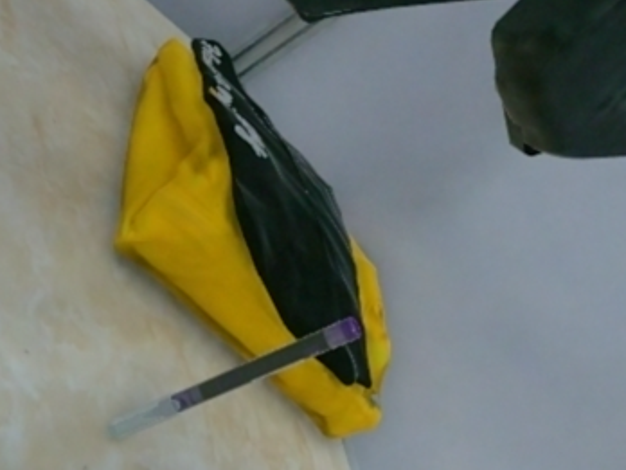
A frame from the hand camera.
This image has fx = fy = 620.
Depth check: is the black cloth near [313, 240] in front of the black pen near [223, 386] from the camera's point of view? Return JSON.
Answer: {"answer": false}
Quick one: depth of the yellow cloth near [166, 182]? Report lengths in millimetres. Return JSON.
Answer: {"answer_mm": 393}
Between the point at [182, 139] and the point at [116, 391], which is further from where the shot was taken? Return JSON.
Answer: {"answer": "point at [182, 139]"}
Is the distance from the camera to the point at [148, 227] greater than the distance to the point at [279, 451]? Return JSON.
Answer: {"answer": false}
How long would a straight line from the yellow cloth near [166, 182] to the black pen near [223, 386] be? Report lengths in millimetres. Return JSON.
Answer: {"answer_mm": 160}
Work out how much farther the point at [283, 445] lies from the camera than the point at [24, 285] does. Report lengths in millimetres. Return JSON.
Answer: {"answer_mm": 154}
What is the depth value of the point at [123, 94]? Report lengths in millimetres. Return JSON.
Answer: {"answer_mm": 482}
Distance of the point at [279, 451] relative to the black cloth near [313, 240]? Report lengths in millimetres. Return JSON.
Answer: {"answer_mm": 161}
